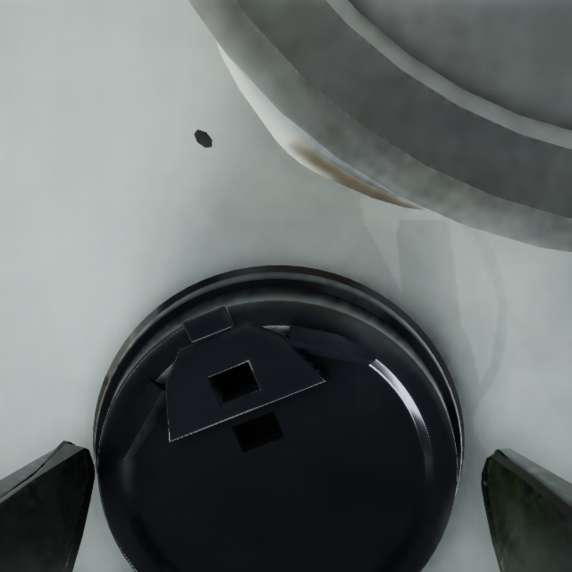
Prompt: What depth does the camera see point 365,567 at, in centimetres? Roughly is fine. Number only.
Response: 15

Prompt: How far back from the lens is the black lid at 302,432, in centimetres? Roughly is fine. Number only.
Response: 15

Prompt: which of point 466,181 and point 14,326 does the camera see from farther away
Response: point 14,326

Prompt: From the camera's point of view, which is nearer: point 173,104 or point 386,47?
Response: point 386,47

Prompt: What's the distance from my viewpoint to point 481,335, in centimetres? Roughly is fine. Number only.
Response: 16

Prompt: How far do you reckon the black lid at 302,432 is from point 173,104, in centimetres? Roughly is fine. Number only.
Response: 8

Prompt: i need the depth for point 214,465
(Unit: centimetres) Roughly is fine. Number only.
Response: 15

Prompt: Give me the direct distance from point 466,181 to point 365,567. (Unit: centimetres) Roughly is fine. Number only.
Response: 14

